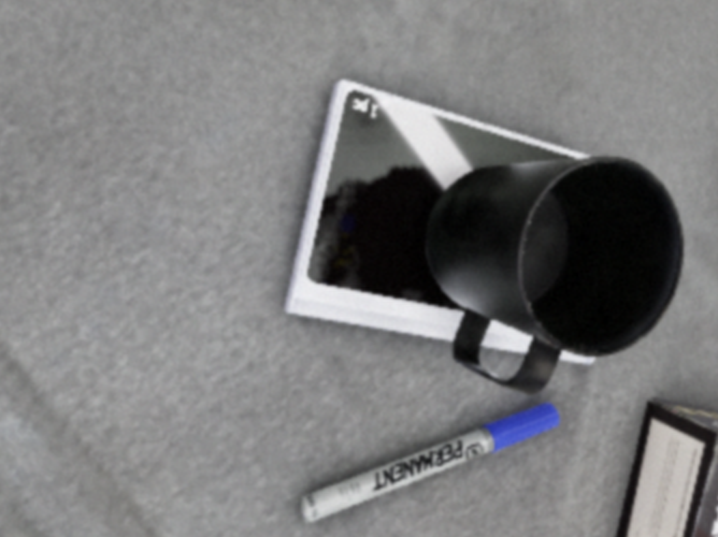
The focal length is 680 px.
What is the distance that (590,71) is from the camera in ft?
1.323

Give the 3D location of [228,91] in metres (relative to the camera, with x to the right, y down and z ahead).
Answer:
(-0.065, -0.089, 0.338)

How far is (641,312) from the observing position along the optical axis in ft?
0.973

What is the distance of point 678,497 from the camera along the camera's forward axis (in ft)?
1.347

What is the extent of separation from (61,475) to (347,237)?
17.8 centimetres

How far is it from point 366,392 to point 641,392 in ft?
0.638

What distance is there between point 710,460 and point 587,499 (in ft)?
0.272

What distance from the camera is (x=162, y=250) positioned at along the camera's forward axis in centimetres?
33.8

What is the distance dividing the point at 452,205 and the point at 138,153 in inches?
6.06

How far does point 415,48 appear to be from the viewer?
366mm

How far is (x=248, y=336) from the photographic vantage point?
356 millimetres

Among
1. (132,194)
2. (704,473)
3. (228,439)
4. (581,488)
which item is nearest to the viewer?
(132,194)

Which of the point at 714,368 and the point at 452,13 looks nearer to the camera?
the point at 452,13

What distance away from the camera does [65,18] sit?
312mm

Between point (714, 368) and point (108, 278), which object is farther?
point (714, 368)

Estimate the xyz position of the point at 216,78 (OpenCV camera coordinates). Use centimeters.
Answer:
(-7.1, -9.4, 33.5)

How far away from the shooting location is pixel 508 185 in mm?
291
